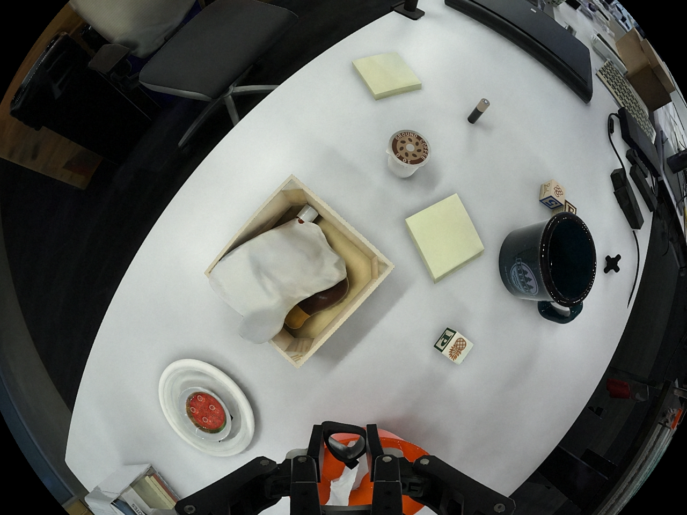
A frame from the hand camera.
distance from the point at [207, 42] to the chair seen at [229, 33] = 84 millimeters
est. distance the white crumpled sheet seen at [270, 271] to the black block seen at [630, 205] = 663 millimeters
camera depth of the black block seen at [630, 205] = 281 millimeters
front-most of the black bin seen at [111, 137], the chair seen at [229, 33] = the chair
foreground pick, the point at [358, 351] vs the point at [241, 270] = the point at [241, 270]
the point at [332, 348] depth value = 285 millimeters
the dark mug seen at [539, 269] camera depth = 210 millimeters
